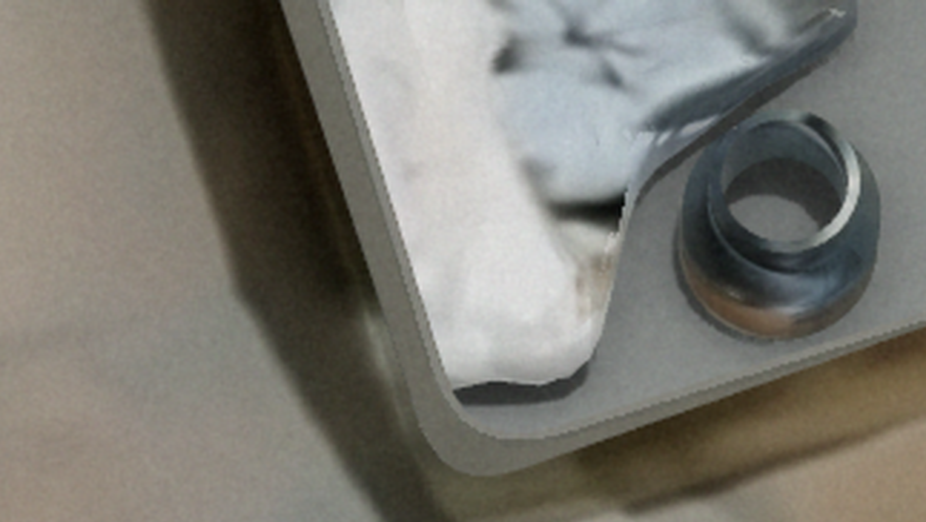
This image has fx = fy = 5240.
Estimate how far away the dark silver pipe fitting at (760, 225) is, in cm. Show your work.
True size ≈ 4.6 cm
Edge pixels: (680, 225), (880, 225)
Apparent size = 880 - 680 = 200 px
Depth = focal length * true size / apparent size = 5240 * 4.6 / 200 = 120.5 cm
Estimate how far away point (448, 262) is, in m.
1.202
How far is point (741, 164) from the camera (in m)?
1.214
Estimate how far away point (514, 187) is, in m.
1.203
